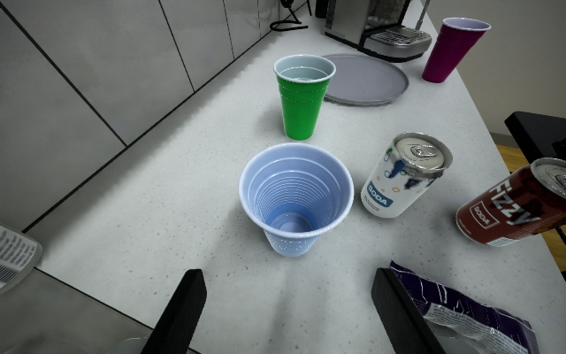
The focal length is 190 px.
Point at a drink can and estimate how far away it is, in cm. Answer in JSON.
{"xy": [508, 218], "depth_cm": 19.0}
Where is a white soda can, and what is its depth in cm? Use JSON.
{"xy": [381, 194], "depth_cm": 21.8}
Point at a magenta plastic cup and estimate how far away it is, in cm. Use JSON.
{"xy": [449, 42], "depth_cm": 41.5}
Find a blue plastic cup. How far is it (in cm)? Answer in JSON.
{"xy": [316, 195], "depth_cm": 20.6}
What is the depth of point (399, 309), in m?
0.073
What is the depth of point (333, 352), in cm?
17.2
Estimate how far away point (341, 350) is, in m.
0.173
